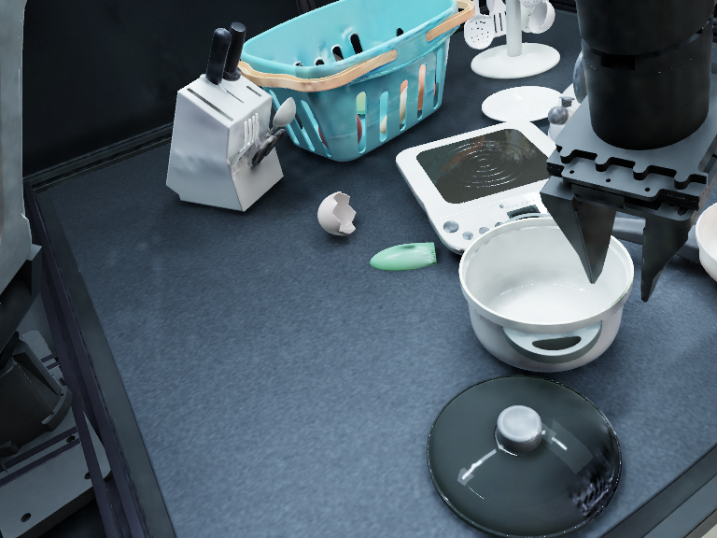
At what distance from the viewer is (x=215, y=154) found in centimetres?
61.7

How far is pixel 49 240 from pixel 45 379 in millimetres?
273

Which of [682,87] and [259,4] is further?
[259,4]

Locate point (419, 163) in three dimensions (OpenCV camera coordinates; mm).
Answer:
(61, -105, 602)

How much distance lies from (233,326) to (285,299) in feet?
0.16

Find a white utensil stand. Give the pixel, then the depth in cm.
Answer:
(510, 63), 82.3 cm

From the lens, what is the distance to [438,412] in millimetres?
404

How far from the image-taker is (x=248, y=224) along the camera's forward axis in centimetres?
63.7

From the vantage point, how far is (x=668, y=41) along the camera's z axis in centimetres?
24.9

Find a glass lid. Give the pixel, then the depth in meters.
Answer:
[499, 470], 0.344 meters

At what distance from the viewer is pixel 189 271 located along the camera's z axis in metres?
0.59

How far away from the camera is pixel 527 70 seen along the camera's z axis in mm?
803

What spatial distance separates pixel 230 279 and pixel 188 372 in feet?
0.37

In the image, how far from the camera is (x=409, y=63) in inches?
25.27

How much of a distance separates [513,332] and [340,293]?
0.18 m

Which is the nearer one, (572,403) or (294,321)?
(572,403)

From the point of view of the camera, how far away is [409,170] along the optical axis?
59.6 centimetres

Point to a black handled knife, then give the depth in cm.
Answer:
[218, 43], 57.2 cm

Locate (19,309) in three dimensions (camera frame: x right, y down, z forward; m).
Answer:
(-0.212, 0.025, 0.390)

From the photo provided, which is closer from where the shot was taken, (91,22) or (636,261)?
(636,261)
